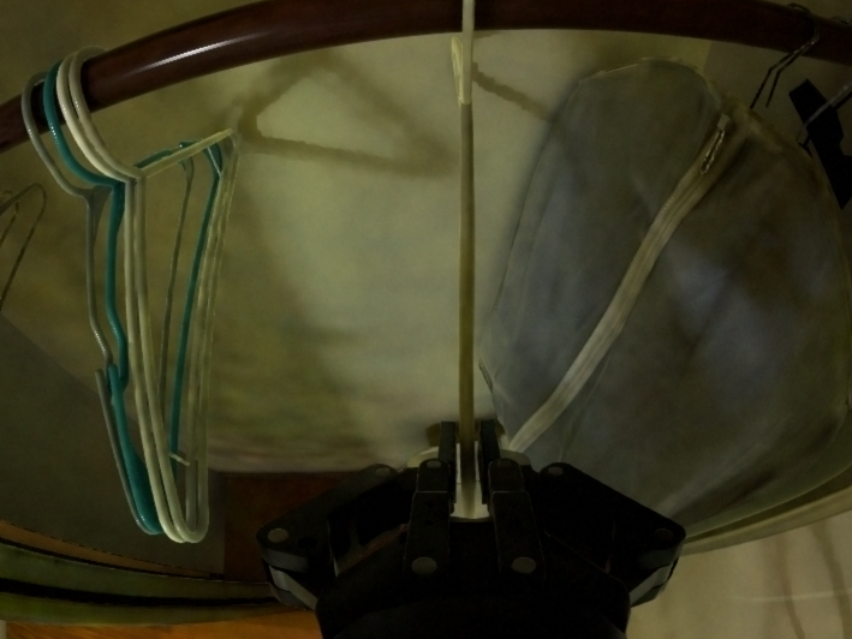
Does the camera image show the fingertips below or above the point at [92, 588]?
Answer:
above
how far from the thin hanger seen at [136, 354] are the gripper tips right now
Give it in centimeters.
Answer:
19.9
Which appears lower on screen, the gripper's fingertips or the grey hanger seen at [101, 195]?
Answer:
the gripper's fingertips
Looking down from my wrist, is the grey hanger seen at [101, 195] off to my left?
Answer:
yes
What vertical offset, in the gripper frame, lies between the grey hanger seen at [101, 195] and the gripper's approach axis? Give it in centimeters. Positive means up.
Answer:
+12.6
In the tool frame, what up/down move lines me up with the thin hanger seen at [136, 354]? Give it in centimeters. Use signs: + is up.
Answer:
+2.7
